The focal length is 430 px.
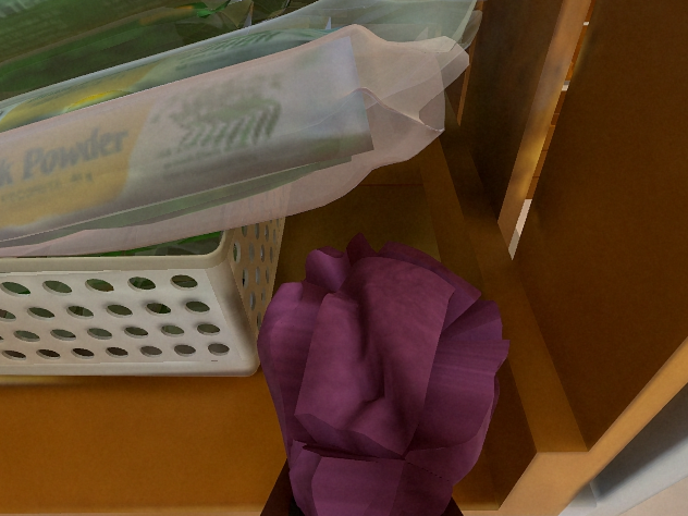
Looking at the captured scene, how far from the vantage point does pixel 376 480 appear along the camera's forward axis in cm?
11.1

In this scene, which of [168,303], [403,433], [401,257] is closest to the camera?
[403,433]

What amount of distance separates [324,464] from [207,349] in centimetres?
11.5

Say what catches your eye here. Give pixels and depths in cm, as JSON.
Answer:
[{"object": "white perforated plastic basket", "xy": [224, 305], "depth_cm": 17.9}, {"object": "purple cloth", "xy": [418, 331], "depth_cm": 12.1}]

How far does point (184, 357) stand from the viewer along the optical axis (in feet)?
0.699

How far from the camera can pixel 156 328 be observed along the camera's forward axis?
0.631ft

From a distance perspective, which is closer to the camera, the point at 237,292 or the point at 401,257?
the point at 401,257

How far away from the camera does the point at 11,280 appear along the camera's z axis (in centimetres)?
16.3

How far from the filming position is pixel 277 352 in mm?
137

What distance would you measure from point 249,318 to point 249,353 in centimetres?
2.3

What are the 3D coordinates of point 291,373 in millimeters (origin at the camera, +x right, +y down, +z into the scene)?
(-17, 37, 137)

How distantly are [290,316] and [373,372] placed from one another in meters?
0.036

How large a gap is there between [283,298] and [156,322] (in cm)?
7.4

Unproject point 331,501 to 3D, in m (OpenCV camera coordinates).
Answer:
(-0.003, 0.062, 0.109)

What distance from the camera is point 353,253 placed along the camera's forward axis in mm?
162

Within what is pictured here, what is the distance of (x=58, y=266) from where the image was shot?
15.9 cm

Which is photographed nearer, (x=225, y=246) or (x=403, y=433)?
(x=403, y=433)

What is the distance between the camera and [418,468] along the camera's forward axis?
0.365ft
